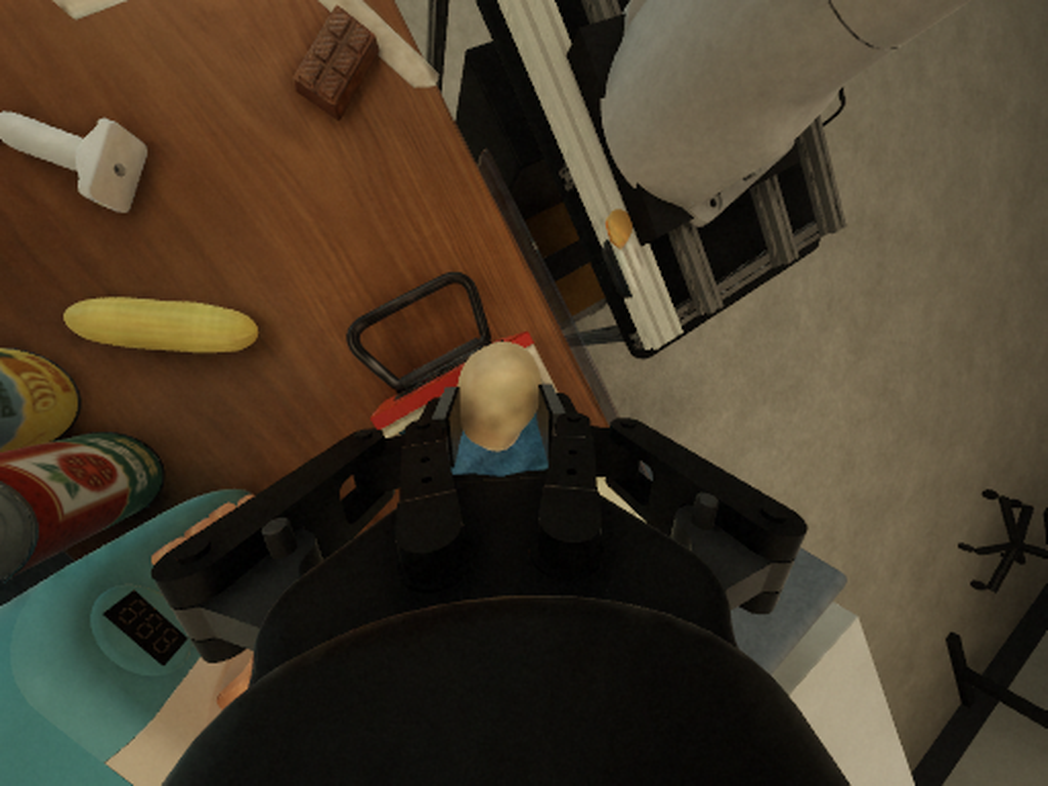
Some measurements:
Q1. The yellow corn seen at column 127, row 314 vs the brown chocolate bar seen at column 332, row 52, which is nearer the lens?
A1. The yellow corn

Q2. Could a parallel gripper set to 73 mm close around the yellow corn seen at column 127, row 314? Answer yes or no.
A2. Yes

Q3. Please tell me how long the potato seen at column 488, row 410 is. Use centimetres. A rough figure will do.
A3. 5 cm

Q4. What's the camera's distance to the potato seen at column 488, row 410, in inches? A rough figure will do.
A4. 6 in

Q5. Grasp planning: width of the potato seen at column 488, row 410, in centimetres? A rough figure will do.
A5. 4 cm

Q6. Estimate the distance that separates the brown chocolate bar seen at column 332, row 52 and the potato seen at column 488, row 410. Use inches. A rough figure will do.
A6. 11 in

